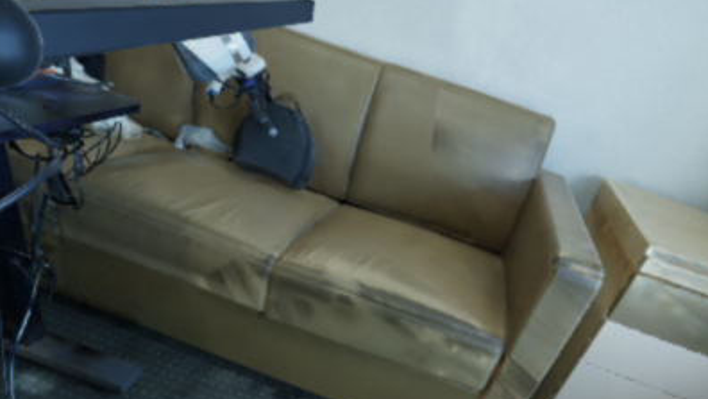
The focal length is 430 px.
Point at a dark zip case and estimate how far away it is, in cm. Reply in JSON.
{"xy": [292, 138], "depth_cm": 128.0}
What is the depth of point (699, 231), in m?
1.196
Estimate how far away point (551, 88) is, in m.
1.393
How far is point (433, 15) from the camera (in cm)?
137.1
